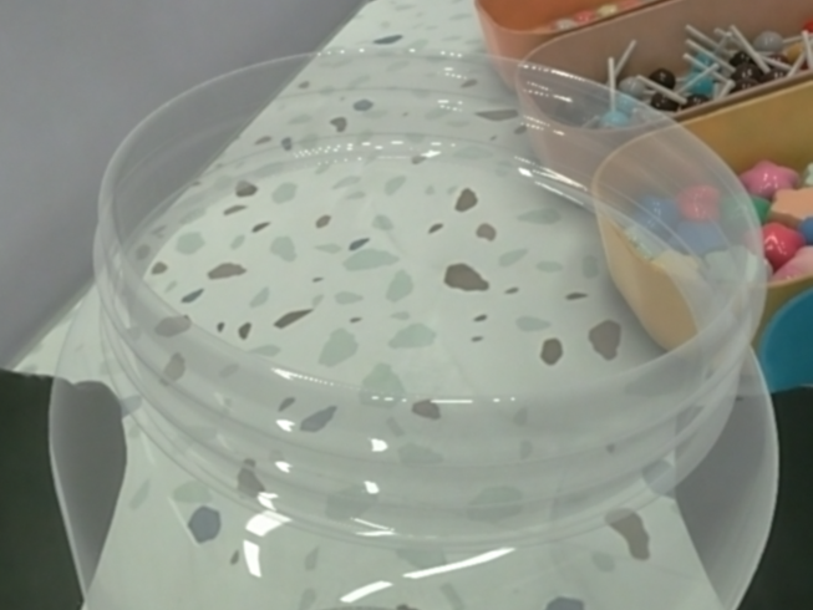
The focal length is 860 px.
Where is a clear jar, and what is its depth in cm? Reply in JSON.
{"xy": [370, 417], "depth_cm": 5.4}
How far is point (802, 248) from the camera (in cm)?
31.4
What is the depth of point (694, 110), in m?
0.349
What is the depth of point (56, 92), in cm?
46.8
